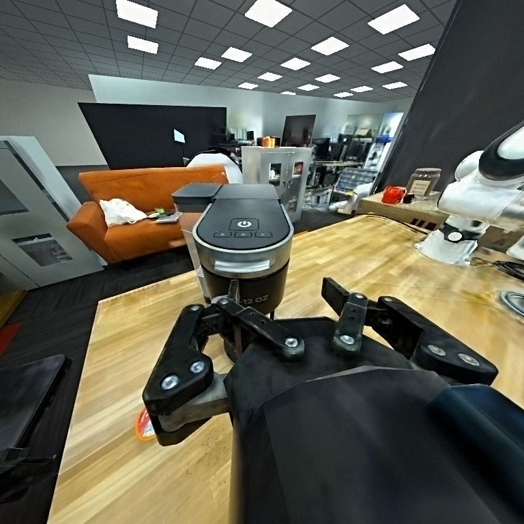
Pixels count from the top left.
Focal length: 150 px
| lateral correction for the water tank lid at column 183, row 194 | left |
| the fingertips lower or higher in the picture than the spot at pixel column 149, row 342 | higher |
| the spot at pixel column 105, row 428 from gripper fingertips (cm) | 39 |
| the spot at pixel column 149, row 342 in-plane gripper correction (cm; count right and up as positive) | -28, -23 |
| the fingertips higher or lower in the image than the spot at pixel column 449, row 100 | lower |
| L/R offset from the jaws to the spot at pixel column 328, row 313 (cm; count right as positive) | 19 |
